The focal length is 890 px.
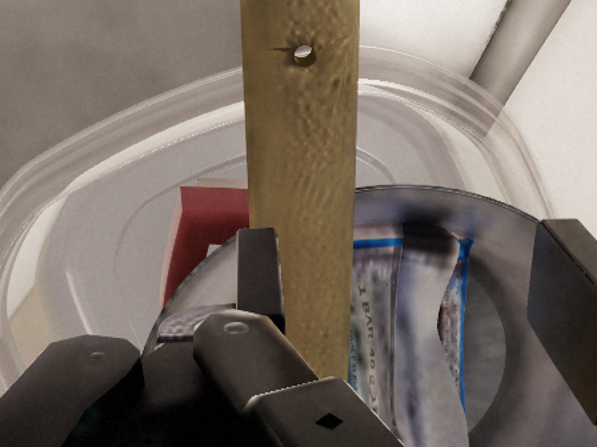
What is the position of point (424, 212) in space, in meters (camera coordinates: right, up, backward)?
(0.032, 0.003, -0.228)

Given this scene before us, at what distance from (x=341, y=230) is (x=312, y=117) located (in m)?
0.028

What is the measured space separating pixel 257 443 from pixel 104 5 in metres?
0.192

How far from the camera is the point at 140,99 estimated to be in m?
0.272

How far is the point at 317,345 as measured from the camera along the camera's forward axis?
0.716 ft

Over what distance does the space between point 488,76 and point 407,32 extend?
0.028 m

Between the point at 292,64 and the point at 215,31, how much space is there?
0.081 metres

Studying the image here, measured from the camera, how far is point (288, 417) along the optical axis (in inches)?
3.66

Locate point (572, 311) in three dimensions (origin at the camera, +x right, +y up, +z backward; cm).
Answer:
(4.5, -1.5, -14.8)

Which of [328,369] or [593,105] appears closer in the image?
[328,369]

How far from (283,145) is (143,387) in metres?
0.094

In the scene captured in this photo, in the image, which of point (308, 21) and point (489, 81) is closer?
point (308, 21)

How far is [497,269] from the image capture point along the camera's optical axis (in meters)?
0.250

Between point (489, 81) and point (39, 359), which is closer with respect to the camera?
point (39, 359)

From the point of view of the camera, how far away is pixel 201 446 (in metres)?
0.120

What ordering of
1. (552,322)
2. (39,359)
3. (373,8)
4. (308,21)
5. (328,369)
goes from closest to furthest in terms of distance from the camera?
(39,359)
(552,322)
(308,21)
(328,369)
(373,8)

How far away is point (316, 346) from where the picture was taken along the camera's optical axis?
218 millimetres

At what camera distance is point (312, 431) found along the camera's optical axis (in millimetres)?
90

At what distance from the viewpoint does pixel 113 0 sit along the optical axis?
0.854ft

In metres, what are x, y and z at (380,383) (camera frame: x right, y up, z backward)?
(0.022, -0.043, -0.237)

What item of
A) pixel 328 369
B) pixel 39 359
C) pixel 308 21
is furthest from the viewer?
pixel 328 369

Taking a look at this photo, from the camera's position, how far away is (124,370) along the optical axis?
0.361 ft

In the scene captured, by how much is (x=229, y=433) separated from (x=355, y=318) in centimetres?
12.1
